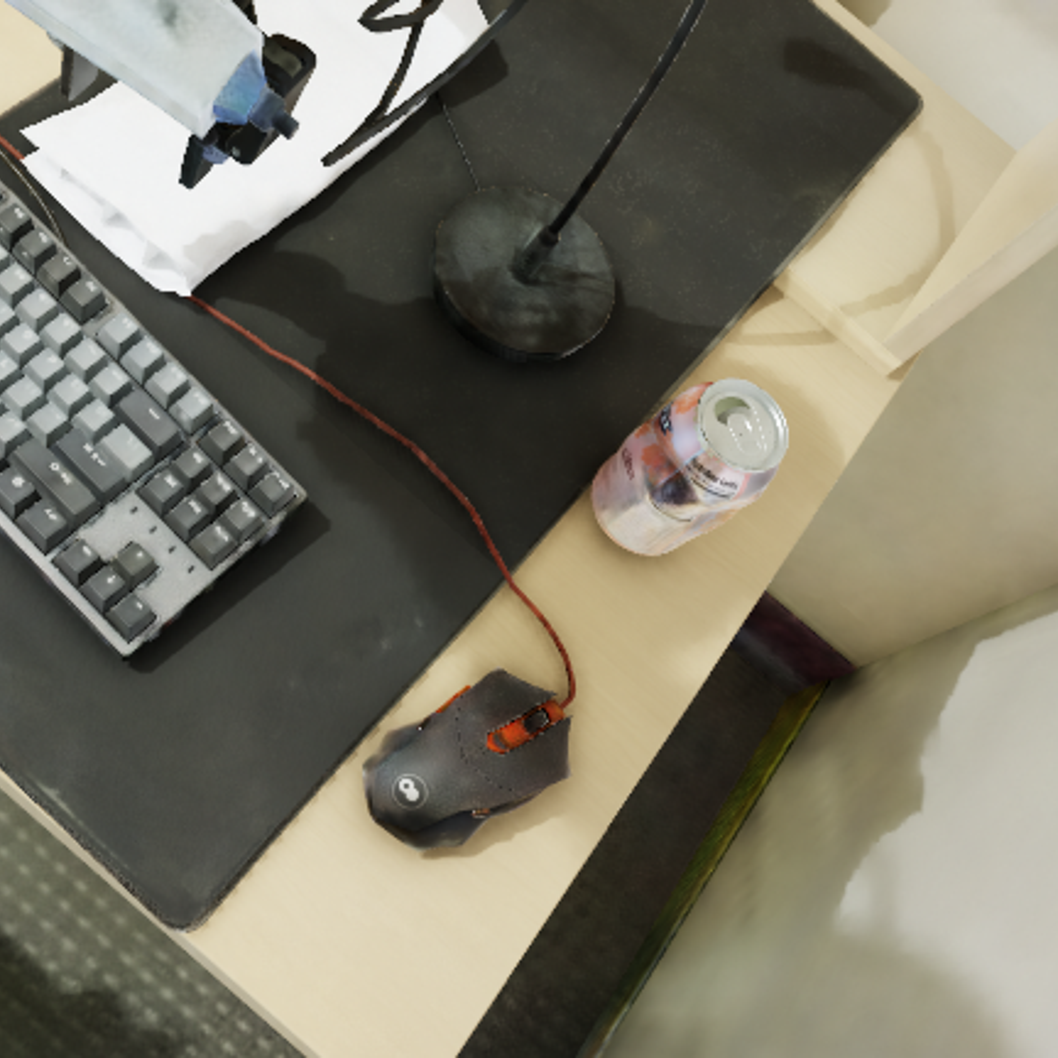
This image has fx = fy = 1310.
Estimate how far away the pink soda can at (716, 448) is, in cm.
75.9
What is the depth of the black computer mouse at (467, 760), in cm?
66.6
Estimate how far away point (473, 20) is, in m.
0.84
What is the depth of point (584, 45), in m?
0.89
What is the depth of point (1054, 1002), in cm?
87.0
